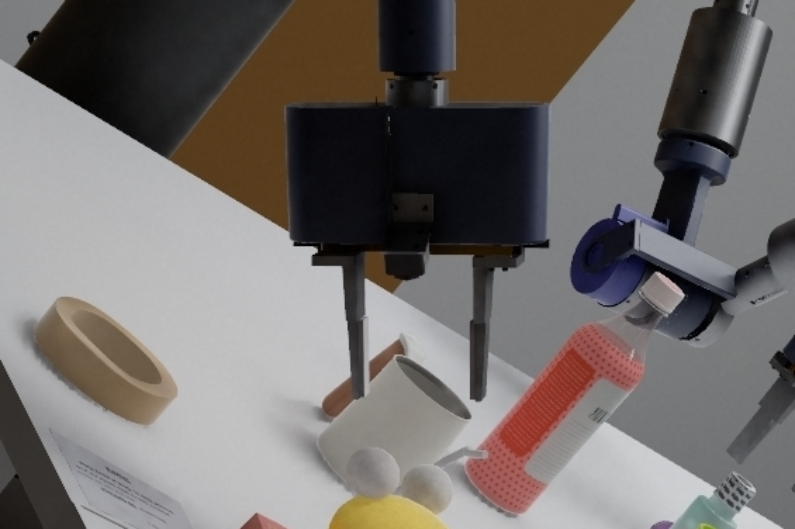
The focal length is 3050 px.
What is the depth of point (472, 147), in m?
1.818
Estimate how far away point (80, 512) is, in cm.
175.3
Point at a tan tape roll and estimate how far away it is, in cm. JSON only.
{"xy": [102, 343], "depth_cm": 201.4}
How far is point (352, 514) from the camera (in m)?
1.850
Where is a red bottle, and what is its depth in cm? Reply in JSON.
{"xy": [577, 383], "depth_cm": 236.3}
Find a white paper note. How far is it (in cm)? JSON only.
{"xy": [137, 512], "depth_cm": 181.1}
